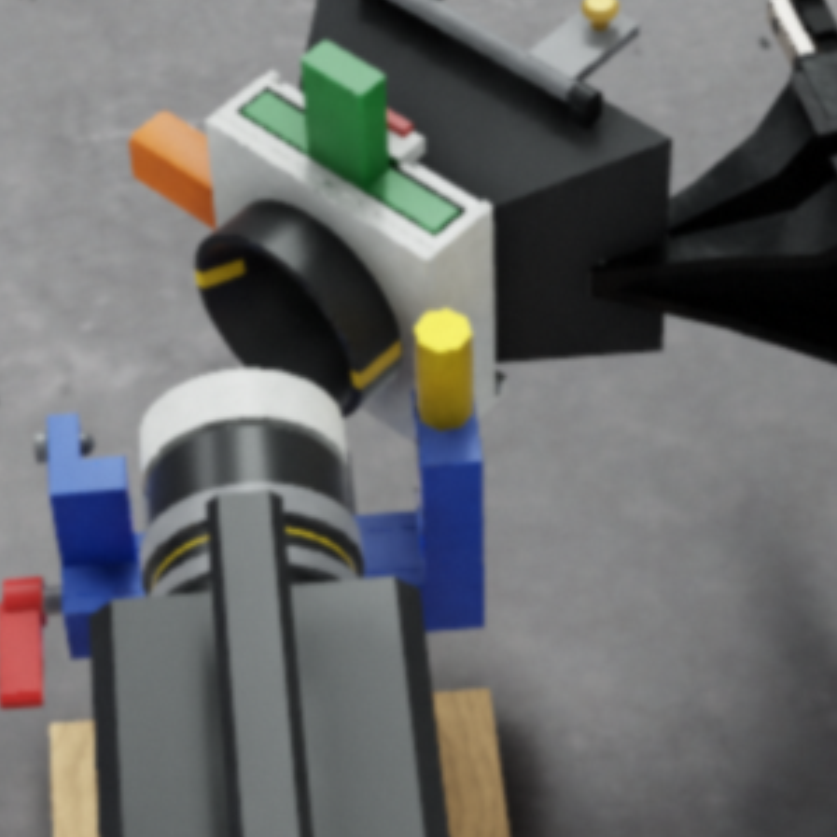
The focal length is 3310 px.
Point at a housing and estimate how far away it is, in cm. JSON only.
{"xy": [466, 256], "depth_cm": 86.6}
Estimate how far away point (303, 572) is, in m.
0.818
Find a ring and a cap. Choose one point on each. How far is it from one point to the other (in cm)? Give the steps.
Ring: pixel (326, 323), depth: about 92.3 cm
Cap: pixel (202, 412), depth: about 85.0 cm
Offset across the image: about 4.4 cm
Depth offset = 92.3 - 85.0 = 7.3 cm
Distance = sqrt(offset across the image^2 + depth offset^2) = sqrt(4.4^2 + 7.3^2) = 8.5 cm
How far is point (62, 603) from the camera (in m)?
0.908
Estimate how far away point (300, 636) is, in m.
0.782
